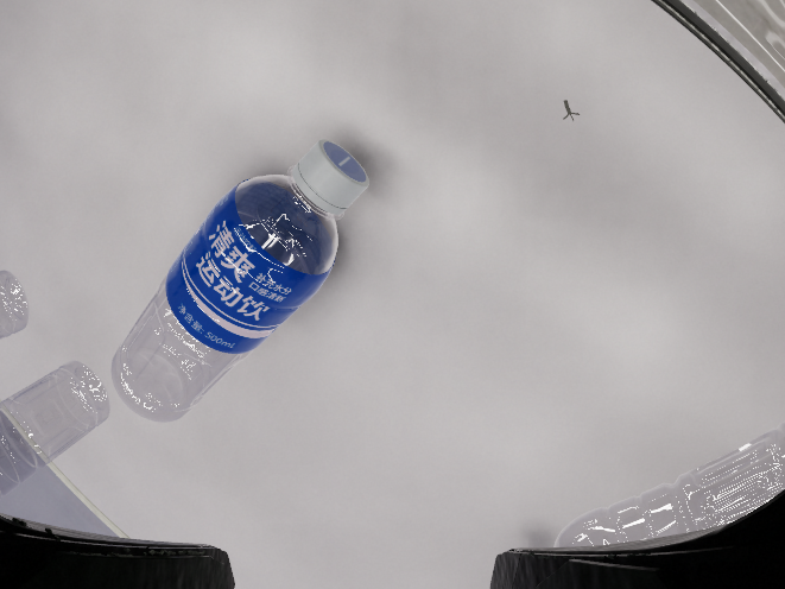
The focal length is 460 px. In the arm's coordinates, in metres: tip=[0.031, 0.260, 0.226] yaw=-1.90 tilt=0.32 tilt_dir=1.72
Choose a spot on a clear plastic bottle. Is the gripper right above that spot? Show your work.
Clear plastic bottle: pixel (209, 314)
Going straight down, the gripper lands at: (458, 287)
Gap right in the picture ~ -0.107 m
Gap up in the picture ~ -0.002 m
Picture right, in the arm's axes = (cos(yaw), sin(yaw)) = (cos(-1.90), sin(-1.90)) = (-0.323, -0.946)
Picture up, in the arm's axes = (-sin(yaw), cos(yaw)) = (0.946, -0.323)
Move = gap right * picture right + gap up * picture up = -0.107 * (-0.323, -0.946) + (-0.002) * (0.946, -0.323) = (0.033, 0.102) m
Goal = tip + move = (0.031, 0.260) + (0.033, 0.102) = (0.064, 0.362) m
Distance to move = sqrt(0.033**2 + 0.102**2) = 0.107 m
Lined up (within 0.02 m)? 0.107 >= 0.02, so no
